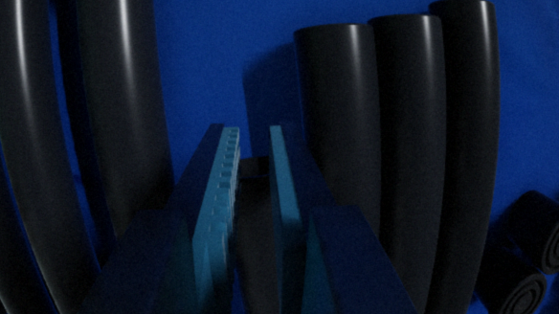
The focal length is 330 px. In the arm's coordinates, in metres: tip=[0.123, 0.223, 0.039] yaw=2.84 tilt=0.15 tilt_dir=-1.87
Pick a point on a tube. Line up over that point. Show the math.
Tube: pixel (132, 106)
Spot straight below the gripper: (254, 133)
Offset right in the image ~ -0.034 m
Offset up in the image ~ 0.015 m
Image right, in the arm's axes = (cos(yaw), sin(yaw)) = (cos(2.84), sin(2.84)) = (-0.955, 0.297)
Image up, in the arm's axes = (-sin(yaw), cos(yaw)) = (-0.297, -0.955)
Move = offset right * image right + offset up * image up = -0.034 * (-0.955, 0.297) + 0.015 * (-0.297, -0.955) = (0.028, -0.024) m
Target = tip + move = (0.123, 0.223) + (0.028, -0.024) = (0.151, 0.199) m
Length of the move = sqrt(0.028**2 + (-0.024)**2) = 0.037 m
Lined up before moving (within 0.02 m)? 0.037 >= 0.02, so no
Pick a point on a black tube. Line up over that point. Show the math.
Black tube: pixel (32, 87)
Spot straight below the gripper: (254, 133)
Offset right in the image ~ -0.072 m
Offset up in the image ~ 0.024 m
Image right, in the arm's axes = (cos(yaw), sin(yaw)) = (cos(2.84), sin(2.84)) = (-0.955, 0.297)
Image up, in the arm's axes = (-sin(yaw), cos(yaw)) = (-0.297, -0.955)
Move = offset right * image right + offset up * image up = -0.072 * (-0.955, 0.297) + 0.024 * (-0.297, -0.955) = (0.062, -0.044) m
Target = tip + move = (0.123, 0.223) + (0.062, -0.044) = (0.185, 0.179) m
Length of the move = sqrt(0.062**2 + (-0.044)**2) = 0.076 m
Lined up before moving (within 0.02 m)? 0.076 >= 0.02, so no
